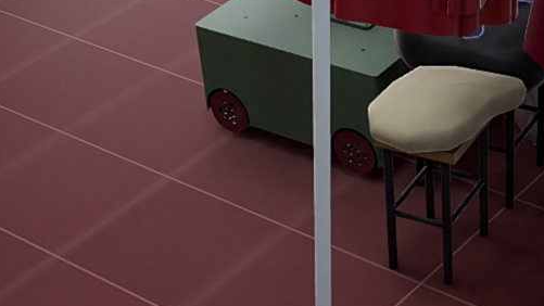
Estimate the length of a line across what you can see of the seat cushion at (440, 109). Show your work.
Actual size: about 31.6 cm
Edge pixels: (368, 109), (511, 109)
Size in pixels = 511 - 368 = 143 px
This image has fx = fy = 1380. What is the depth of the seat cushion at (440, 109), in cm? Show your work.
Depth = focal length * actual size / size in pixels = 1380 * 31.6 / 143 = 305.0 cm
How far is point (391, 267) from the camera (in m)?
3.214
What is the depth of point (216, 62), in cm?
362.7
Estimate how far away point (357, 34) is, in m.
3.493
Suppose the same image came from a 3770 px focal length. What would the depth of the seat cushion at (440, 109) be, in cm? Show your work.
Depth = focal length * actual size / size in pixels = 3770 * 31.6 / 143 = 833.1 cm
